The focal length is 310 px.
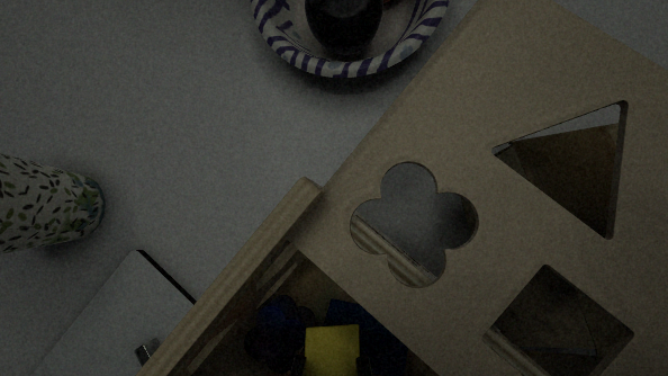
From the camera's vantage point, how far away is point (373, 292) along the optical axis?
11.4 cm

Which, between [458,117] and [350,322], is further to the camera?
[350,322]

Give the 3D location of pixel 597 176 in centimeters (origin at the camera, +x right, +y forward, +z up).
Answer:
(15.1, 17.8, 0.7)

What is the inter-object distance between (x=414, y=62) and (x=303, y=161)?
0.122 meters

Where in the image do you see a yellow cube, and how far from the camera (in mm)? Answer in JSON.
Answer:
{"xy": [339, 367], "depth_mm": 151}

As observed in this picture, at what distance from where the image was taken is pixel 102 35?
29.4 cm

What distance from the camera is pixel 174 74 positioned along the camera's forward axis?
28.1 centimetres

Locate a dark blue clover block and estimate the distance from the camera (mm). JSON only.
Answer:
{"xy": [278, 343], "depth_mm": 209}

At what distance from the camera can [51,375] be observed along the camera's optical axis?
260 millimetres

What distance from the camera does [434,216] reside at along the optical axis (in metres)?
0.241

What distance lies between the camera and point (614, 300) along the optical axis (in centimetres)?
10.4

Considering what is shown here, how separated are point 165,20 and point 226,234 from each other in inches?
8.08

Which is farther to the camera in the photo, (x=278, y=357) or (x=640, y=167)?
(x=278, y=357)

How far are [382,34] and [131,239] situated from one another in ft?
0.912

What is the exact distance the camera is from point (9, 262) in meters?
0.284

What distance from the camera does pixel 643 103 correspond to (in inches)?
4.30

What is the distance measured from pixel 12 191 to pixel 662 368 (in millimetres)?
333

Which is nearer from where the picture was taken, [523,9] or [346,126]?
[523,9]

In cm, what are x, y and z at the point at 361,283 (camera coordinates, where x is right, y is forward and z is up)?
(1.0, 11.5, -3.6)
